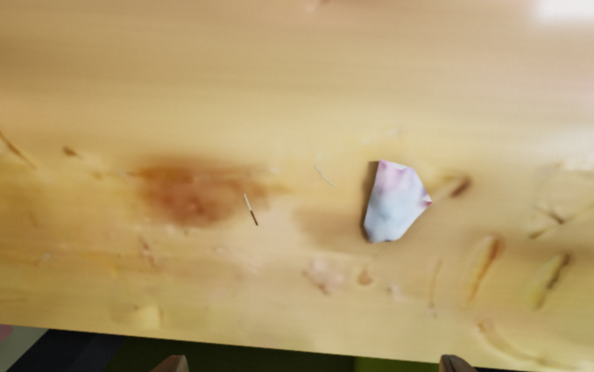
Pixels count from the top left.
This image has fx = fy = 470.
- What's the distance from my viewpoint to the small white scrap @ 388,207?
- About 0.233 m.
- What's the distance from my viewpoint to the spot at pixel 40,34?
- About 0.233 m.
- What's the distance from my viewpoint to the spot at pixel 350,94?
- About 0.230 m.
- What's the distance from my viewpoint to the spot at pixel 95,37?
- About 0.232 m.
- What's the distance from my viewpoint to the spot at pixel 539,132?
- About 0.228 m.
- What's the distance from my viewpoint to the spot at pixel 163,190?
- About 0.251 m.
